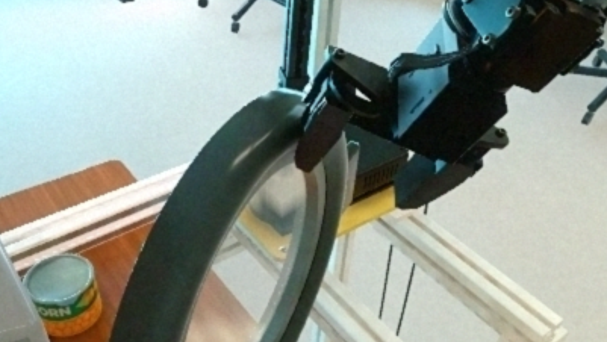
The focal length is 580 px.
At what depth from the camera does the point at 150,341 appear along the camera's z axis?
0.797 ft

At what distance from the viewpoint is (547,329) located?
0.573 m

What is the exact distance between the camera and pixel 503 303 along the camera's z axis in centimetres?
59.6

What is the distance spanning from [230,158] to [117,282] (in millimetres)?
432

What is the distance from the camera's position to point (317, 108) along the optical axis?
0.269m

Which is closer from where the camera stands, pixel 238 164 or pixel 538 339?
pixel 238 164

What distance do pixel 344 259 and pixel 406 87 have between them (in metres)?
0.714

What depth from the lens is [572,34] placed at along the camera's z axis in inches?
8.04

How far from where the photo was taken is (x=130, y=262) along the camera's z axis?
663 millimetres

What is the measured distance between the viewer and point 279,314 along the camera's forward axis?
17.08 inches

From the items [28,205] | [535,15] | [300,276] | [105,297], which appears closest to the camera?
[535,15]

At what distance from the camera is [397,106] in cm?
25.8

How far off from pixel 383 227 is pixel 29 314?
23.83 inches

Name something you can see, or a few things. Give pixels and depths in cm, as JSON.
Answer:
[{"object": "corn can", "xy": [47, 286], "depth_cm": 56.2}]

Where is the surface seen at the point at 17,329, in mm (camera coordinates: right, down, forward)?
(-65, 36, 129)

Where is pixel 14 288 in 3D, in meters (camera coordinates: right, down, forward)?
(-0.070, 0.029, 0.139)

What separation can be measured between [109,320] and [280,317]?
9.91 inches
